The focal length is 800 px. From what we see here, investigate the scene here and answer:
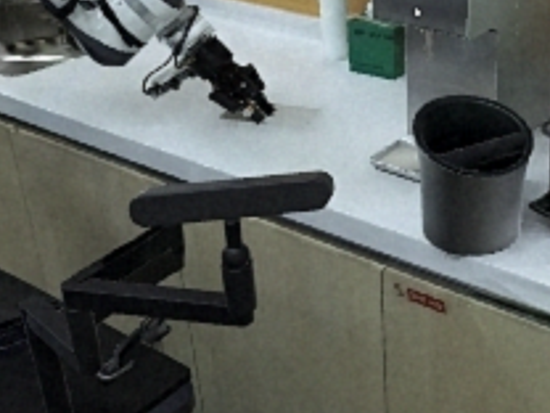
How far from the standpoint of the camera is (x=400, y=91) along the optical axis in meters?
1.642

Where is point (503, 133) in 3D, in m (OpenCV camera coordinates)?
(0.332, -0.103, 1.143)

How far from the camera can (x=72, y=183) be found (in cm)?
178.4

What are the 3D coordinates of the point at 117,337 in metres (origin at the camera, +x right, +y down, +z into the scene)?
(-0.195, 0.170, 1.209)

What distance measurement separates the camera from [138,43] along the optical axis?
4.740 feet

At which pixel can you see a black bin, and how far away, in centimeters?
(479, 138), 117.0 centimeters

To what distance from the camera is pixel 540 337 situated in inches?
43.54

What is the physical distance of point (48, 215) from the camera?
1.907 m

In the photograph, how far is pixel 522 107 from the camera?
1338 mm

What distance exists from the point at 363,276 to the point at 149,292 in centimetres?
54.3

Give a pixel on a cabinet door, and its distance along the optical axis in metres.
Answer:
(318, 366), 1.492 metres

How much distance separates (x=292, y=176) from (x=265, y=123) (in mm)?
816

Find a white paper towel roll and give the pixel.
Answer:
[331,6]

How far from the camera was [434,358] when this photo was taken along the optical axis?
1.277m

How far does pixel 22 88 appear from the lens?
180.3 cm
